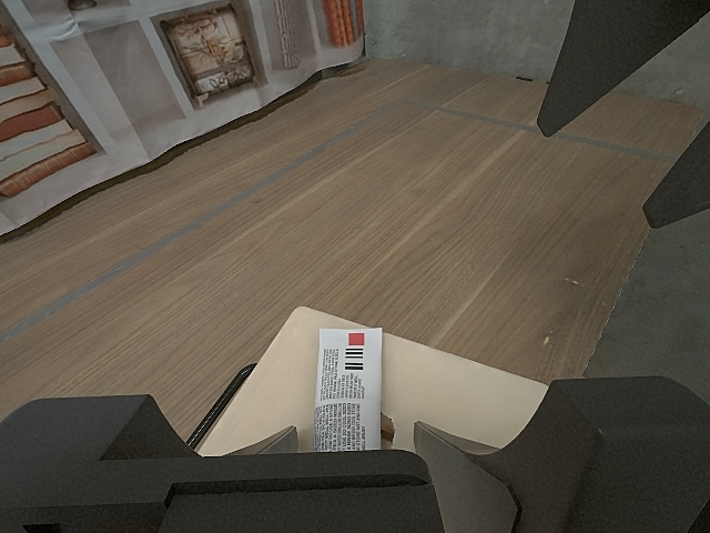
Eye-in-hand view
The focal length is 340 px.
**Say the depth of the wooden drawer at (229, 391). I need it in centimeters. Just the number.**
24.7

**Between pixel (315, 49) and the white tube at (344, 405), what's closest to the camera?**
white tube at (344, 405)

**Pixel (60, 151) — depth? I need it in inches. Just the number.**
19.4

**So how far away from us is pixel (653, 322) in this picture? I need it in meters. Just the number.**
0.856

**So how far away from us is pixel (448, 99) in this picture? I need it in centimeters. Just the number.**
70.5

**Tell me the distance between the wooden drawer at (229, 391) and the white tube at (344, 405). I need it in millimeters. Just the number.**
134

